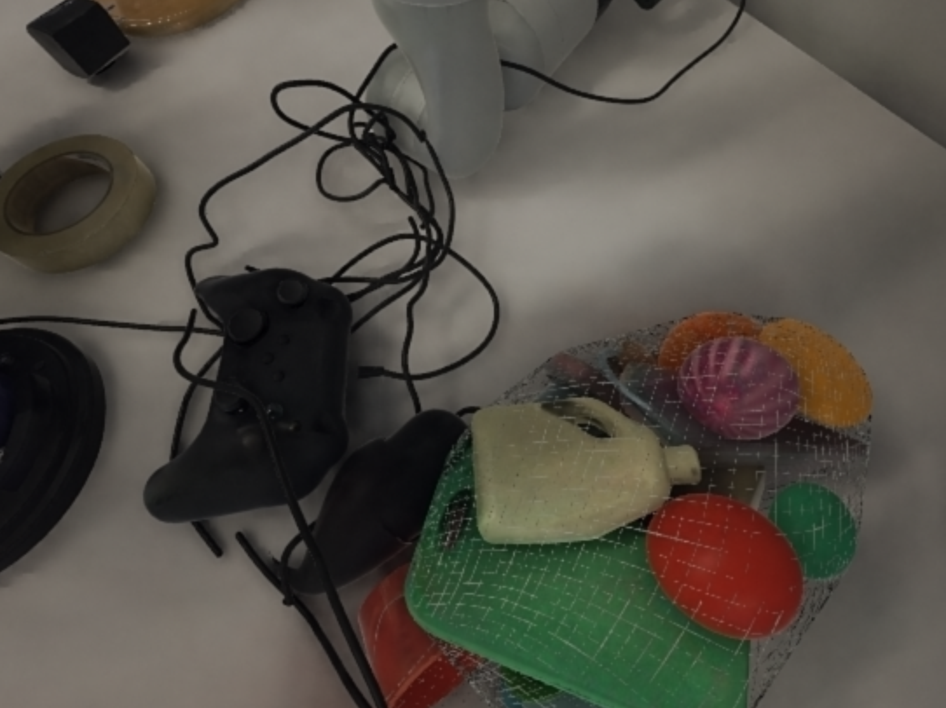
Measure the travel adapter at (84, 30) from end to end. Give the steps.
Real size ~ 7.0 cm
Opposite edges: (54, 60), (108, 7)
Size in pixels = sqrt((108 - 54)**2 + (60 - 7)**2) = 76 px
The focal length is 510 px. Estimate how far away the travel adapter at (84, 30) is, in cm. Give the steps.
Depth = focal length * real size / size in pixels = 510 * 7.0 / 76 = 47.0 cm
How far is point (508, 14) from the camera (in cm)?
37.3
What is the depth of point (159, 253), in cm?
37.9
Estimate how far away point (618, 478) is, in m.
0.208
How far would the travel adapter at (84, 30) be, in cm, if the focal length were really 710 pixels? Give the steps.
Depth = focal length * real size / size in pixels = 710 * 7.0 / 76 = 65.4 cm
